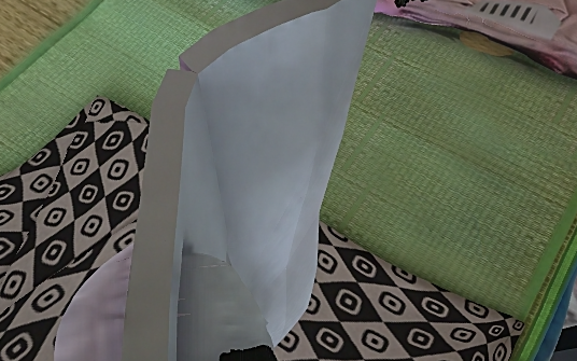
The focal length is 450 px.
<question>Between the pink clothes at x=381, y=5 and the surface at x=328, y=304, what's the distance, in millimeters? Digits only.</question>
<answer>374</answer>
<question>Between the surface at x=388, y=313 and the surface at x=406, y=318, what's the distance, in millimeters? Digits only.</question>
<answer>16</answer>
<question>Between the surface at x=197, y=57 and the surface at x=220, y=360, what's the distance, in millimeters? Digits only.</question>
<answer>57</answer>
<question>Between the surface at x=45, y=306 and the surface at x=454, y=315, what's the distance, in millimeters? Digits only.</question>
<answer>366</answer>
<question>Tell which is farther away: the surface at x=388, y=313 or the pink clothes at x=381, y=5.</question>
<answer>pink clothes at x=381, y=5</answer>
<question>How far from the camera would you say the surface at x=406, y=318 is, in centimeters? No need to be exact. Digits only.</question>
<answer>41</answer>
